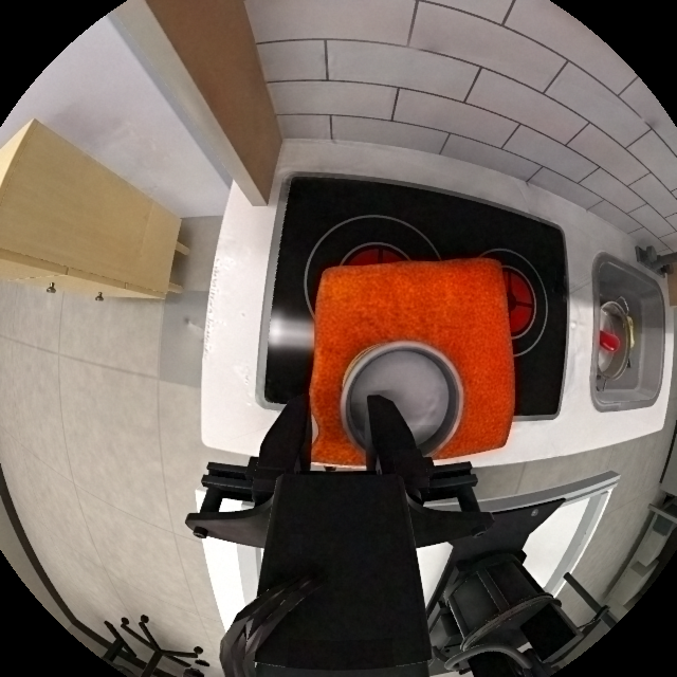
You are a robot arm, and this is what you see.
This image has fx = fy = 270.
From the camera, how far is the drawer at (102, 281), in cm?
38.3 cm

Calculate the distance from the spot at (167, 440) to the drawer at (102, 281). In cm, please.
55.7 cm

how far is it the spot at (248, 96) to the spot at (71, 303)
In cm, please.
117.7 cm

Please give distance of the spot at (425, 370) from the spot at (255, 171). In cm, please.
17.1 cm

Depth-wise, the spot at (167, 440) or the spot at (248, 96): which comes first?
The spot at (248, 96)

From the camera, how far is the spot at (327, 224), in cm?
19.5 cm

